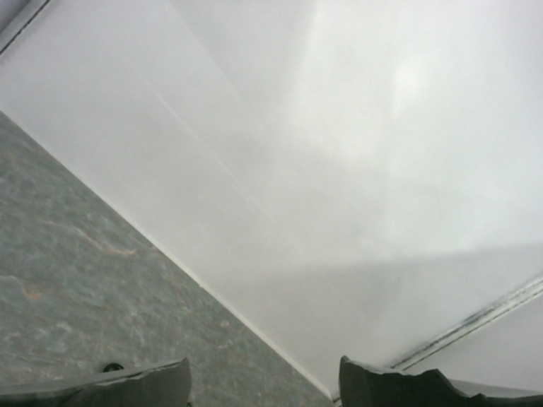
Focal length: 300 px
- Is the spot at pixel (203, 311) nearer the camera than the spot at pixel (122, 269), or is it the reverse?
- the spot at pixel (122, 269)
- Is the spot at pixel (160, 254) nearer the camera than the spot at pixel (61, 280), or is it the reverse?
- the spot at pixel (61, 280)
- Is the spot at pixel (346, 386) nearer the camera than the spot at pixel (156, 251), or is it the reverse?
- the spot at pixel (346, 386)
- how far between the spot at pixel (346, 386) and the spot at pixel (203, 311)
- 62.9 centimetres
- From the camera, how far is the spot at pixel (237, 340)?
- 70.3 centimetres
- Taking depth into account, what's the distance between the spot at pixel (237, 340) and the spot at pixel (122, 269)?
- 31.7 centimetres
